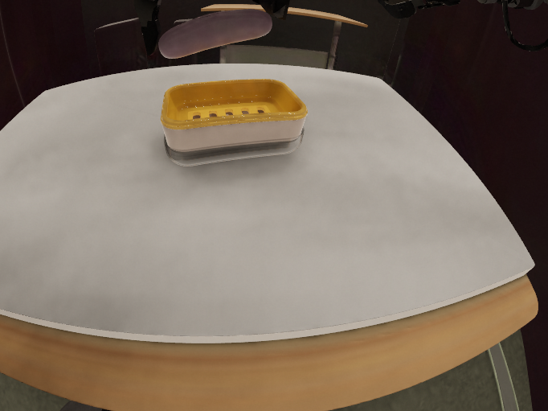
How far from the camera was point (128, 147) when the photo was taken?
9.53 inches

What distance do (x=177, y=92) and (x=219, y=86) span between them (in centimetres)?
4.6

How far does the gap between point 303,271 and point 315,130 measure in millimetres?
185

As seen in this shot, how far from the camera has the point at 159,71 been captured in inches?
16.60

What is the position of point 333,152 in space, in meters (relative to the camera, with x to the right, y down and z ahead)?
(0.063, -0.056, 0.263)

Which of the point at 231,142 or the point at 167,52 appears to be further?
the point at 231,142

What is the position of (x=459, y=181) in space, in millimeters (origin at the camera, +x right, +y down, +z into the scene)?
(228, -31, 259)

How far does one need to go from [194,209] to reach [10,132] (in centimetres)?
44.0

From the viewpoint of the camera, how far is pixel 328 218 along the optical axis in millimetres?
197

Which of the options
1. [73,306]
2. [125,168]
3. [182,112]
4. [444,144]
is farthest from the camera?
[444,144]

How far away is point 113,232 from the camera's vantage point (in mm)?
168

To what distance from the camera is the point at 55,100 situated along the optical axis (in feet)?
1.133

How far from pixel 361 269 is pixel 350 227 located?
37 millimetres

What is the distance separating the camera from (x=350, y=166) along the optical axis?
0.249 meters

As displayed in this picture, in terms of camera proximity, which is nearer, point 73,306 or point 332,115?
point 73,306

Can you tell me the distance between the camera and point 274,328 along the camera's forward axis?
0.444 ft

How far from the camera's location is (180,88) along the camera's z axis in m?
0.239
